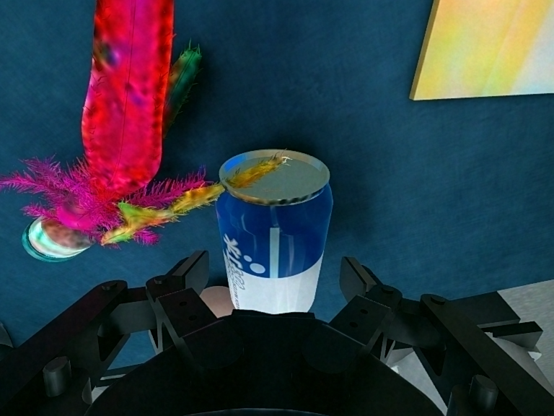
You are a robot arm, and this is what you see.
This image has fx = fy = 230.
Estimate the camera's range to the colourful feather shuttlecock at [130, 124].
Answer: Roughly 10.2 centimetres
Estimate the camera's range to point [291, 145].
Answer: Roughly 14.6 centimetres
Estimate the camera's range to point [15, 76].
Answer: Roughly 12.7 centimetres
